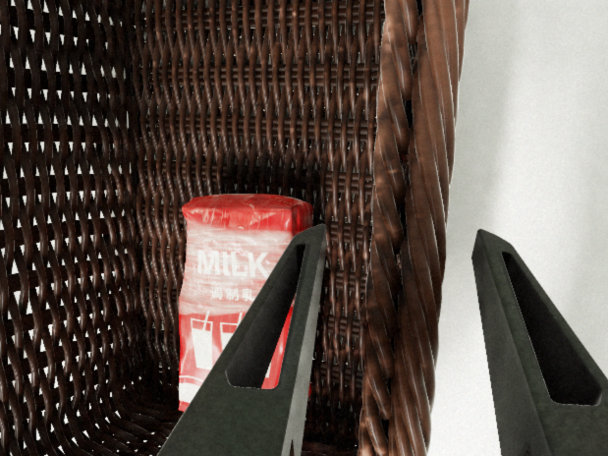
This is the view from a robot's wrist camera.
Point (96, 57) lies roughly seven inches from the fingertips.
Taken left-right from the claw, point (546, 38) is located two inches right.
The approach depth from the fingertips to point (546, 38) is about three inches.
